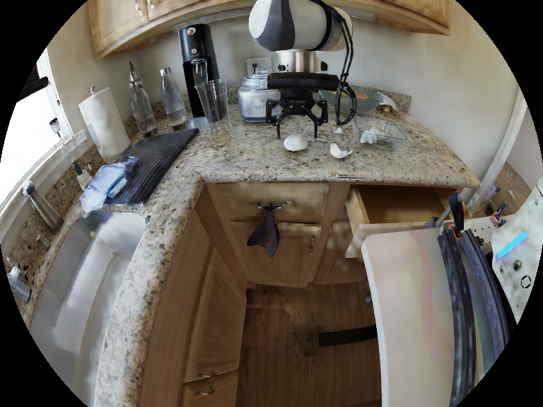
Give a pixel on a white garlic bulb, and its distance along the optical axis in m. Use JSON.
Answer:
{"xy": [290, 140], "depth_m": 0.465}

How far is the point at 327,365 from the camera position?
2.418ft

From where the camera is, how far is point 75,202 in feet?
1.42

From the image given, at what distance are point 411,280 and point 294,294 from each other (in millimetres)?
970

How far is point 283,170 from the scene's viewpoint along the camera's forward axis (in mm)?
432

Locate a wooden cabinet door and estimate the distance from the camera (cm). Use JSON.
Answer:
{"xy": [216, 323], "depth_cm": 53.4}

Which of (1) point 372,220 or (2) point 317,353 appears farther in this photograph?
(2) point 317,353

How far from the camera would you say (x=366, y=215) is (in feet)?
1.39

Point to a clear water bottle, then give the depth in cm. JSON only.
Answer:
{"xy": [171, 87], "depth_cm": 54.9}

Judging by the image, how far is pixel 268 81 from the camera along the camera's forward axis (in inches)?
11.44

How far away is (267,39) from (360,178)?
354 mm

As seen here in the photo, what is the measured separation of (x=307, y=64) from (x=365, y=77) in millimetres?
701

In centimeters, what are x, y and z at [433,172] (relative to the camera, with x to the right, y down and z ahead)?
(47.2, -9.2, 40.5)

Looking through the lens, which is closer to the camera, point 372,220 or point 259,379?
point 372,220

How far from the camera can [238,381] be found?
2.297ft

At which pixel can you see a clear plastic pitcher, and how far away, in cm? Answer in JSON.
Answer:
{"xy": [219, 110], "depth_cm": 55.7}

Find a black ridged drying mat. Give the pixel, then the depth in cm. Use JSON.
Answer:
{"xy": [151, 156], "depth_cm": 52.8}

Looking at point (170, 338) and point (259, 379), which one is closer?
point (170, 338)

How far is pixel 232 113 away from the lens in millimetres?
773

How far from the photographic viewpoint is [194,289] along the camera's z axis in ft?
1.31

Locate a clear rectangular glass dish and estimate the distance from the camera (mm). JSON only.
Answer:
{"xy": [365, 121], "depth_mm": 536}

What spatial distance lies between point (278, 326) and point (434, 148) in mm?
1167

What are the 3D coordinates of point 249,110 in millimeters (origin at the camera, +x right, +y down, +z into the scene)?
(-76, -328, 609)
